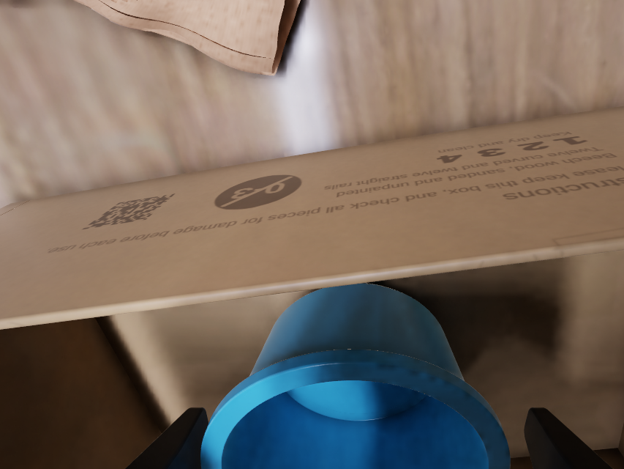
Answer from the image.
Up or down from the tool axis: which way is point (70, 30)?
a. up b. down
a.

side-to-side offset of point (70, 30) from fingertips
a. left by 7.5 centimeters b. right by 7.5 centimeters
a.

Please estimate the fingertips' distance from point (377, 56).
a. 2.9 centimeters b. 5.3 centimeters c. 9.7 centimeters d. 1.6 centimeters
c.

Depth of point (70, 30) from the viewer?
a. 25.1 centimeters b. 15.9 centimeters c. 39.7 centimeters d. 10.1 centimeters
d.

